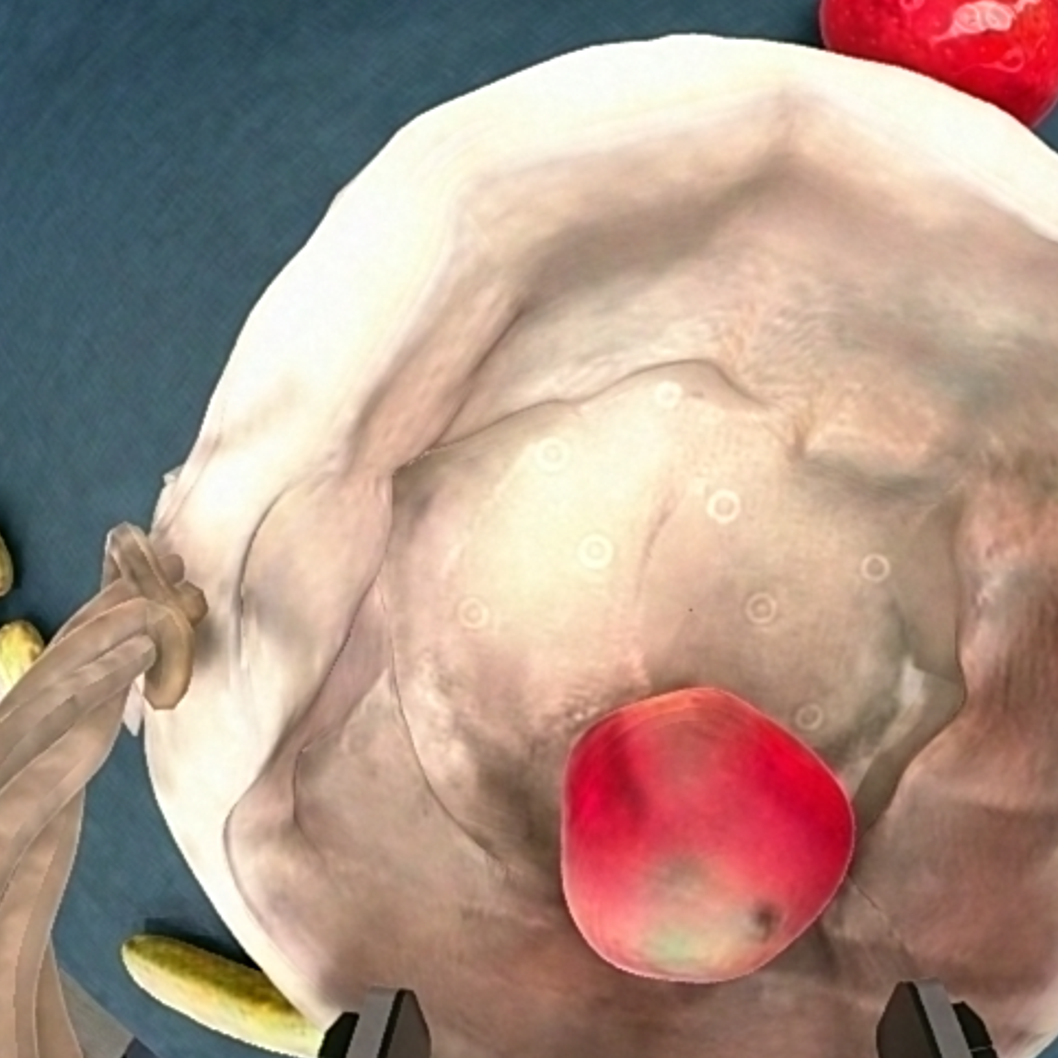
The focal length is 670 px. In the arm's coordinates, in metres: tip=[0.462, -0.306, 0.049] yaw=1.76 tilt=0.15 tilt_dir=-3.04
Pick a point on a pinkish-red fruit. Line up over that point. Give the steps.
Pinkish-red fruit: at (730, 794)
Going straight down, the gripper lands at: (651, 921)
Error right in the image: about 0.018 m
Error up in the image: about 0.020 m
Image right, in the arm's axes = (cos(yaw), sin(yaw)) = (cos(1.76), sin(1.76)) = (-0.188, 0.982)
Image up, in the arm's axes = (-sin(yaw), cos(yaw)) = (-0.982, -0.188)
Move = error right * image right + error up * image up = 0.018 * (-0.188, 0.982) + 0.020 * (-0.982, -0.188) = (-0.023, 0.014) m
Goal = tip + move = (0.462, -0.306) + (-0.023, 0.014) = (0.439, -0.292) m
Length of the move = sqrt((-0.023)^2 + 0.014^2) = 0.027 m
Lined up already (within 0.02 m)? 0.027 >= 0.02, so no
